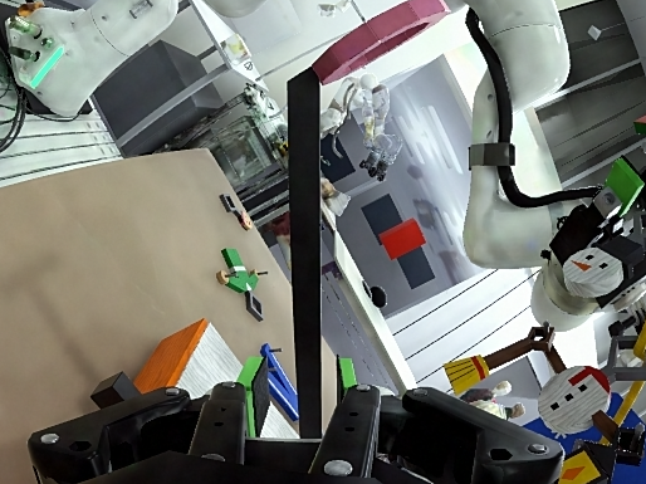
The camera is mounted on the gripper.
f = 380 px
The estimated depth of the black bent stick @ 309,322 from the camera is 16.9 cm.
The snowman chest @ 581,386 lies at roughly 19.3 cm from the camera.
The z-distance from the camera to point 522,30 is 36.8 cm.
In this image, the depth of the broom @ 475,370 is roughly 24.5 cm.
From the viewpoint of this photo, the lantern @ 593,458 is 13.8 cm away.
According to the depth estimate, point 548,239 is 40.9 cm from the camera.
